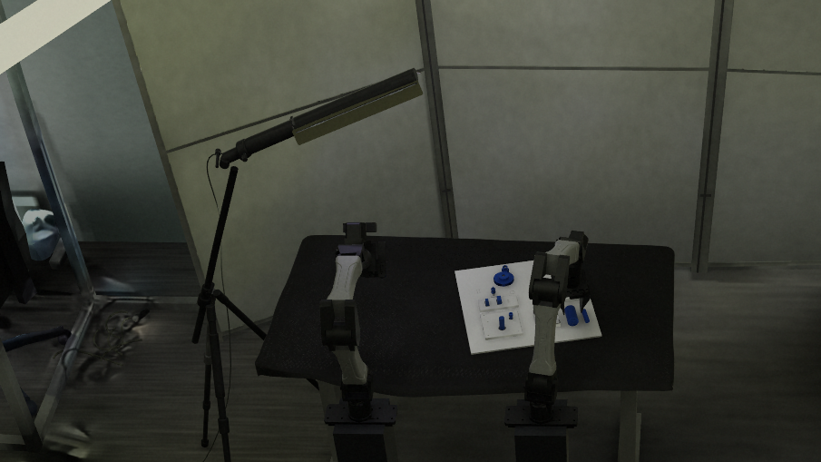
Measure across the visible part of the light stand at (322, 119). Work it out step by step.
True size ≈ 60.0 cm
Opposite edges: (215, 162), (418, 82)
Size in the image = sqrt((418 - 215)^2 + (162 - 82)^2) = 218 px
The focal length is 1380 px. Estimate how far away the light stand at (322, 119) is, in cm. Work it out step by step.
Depth = focal length * true size / size in the image = 1380 * 60.0 / 218 = 379.8 cm
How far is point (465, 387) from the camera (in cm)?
392.1
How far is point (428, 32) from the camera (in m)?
4.672
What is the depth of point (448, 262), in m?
4.307
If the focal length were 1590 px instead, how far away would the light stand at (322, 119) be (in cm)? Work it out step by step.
Depth = focal length * true size / size in the image = 1590 * 60.0 / 218 = 437.6 cm
